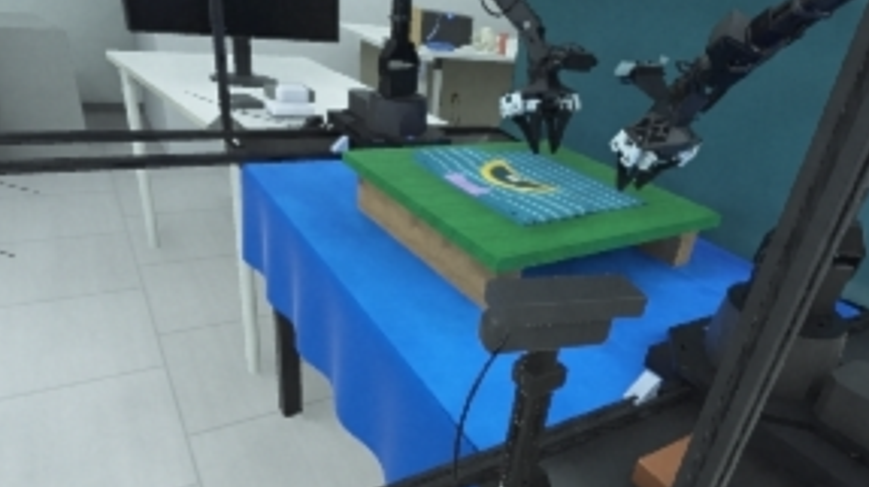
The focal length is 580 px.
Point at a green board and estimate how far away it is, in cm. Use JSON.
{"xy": [431, 213], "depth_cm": 76.6}
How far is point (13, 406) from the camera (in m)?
1.468
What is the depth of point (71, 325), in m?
1.790
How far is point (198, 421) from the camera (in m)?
1.511
